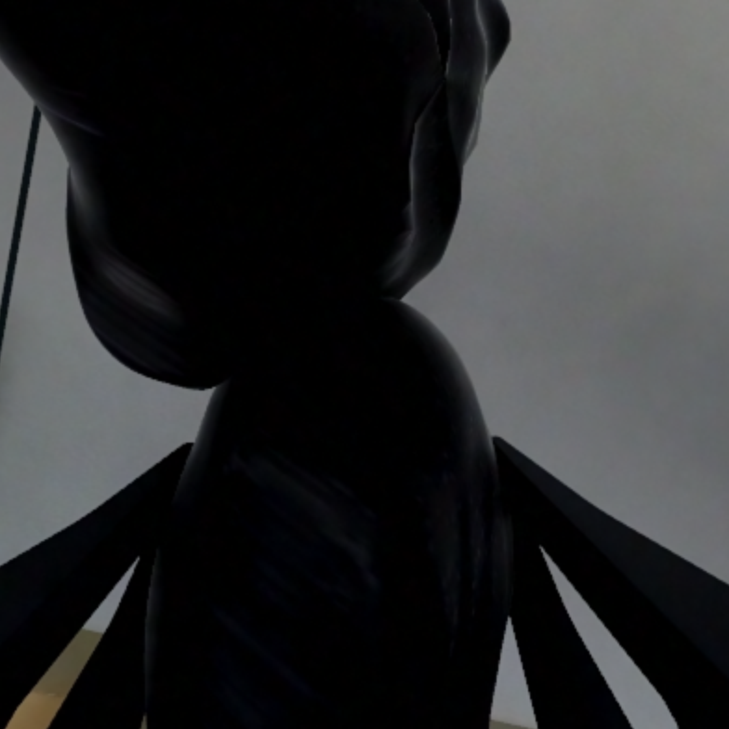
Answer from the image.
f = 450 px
Q1. What is the depth value of the surface at [175, 679]?
A1. Roughly 7.1cm from the viewpoint.

Q2. how far past the surface at [356, 581] is the surface at [488, 350], depth-wise
A2. 13.7cm behind.

Q3. From the camera, how far is the surface at [95, 410]?
A3. Somewhere near 20.6cm.

Q4. Distance of the surface at [95, 393] from the lens?
A4. Around 20.3cm.

Q5. From the camera's point of view, which is nearer: the surface at [64, 402] or the surface at [525, 28]?
A5. the surface at [525, 28]

